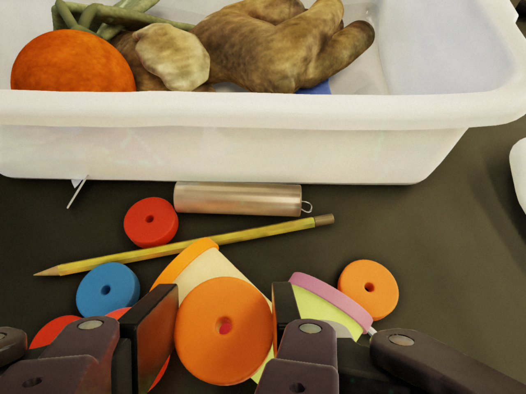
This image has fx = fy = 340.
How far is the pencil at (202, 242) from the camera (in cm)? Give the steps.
Physical size ≈ 19.5 cm
Edges: (33, 275), (334, 217)
Size in pixels = √((334 - 33)² + (275 - 217)²) = 307 px
Depth = focal length × physical size / size in pixels = 340 × 19.5 / 307 = 21.6 cm
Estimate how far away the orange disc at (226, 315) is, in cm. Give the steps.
Physical size ≈ 3.5 cm
Edges: (215, 384), (233, 277)
Size in pixels = √((233 - 215)² + (384 - 277)²) = 109 px
Depth = focal length × physical size / size in pixels = 340 × 3.5 / 109 = 10.9 cm
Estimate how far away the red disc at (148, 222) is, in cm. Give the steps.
Physical size ≈ 3.5 cm
Edges: (124, 227), (177, 217)
Size in pixels = √((177 - 124)² + (227 - 217)²) = 54 px
Depth = focal length × physical size / size in pixels = 340 × 3.5 / 54 = 22.0 cm
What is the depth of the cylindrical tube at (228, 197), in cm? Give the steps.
Physical size ≈ 8.6 cm
Edges: (173, 196), (304, 200)
Size in pixels = √((304 - 173)² + (200 - 196)²) = 131 px
Depth = focal length × physical size / size in pixels = 340 × 8.6 / 131 = 22.3 cm
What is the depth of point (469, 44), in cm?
20.8
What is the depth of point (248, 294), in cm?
12.2
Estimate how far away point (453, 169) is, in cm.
26.4
